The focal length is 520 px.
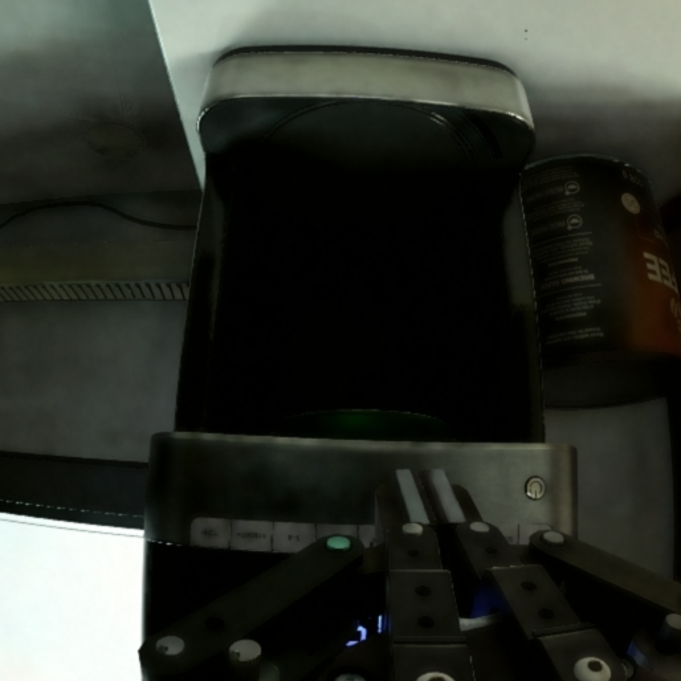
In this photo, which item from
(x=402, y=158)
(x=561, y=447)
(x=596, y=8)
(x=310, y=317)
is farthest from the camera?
(x=310, y=317)

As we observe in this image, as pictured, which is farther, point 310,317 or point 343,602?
point 310,317

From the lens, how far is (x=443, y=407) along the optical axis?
34.2cm

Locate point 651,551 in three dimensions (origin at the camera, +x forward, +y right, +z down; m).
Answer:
(0.451, 0.338, 0.215)

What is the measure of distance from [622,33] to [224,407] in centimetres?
33.1

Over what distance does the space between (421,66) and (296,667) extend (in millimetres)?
290

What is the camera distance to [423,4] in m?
0.24

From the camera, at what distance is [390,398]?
1.190 ft

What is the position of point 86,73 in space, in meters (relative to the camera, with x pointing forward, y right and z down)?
(0.421, -0.243, -0.271)

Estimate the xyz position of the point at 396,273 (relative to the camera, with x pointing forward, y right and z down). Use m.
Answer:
(0.392, 0.043, -0.051)

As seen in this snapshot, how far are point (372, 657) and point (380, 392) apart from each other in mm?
289

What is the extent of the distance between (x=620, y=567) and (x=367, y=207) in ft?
1.00

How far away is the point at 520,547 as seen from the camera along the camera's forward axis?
11.7 centimetres

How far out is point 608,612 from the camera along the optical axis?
9.4cm

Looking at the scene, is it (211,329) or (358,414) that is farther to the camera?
(211,329)

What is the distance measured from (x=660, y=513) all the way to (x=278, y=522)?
1.578 feet

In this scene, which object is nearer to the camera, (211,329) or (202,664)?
(202,664)

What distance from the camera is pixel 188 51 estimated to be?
272mm

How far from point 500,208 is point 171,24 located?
226mm

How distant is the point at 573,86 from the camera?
0.941 ft

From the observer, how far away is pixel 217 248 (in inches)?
11.39

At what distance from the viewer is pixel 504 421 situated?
289 mm

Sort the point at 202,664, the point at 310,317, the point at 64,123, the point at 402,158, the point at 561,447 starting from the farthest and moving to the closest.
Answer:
1. the point at 64,123
2. the point at 310,317
3. the point at 402,158
4. the point at 561,447
5. the point at 202,664
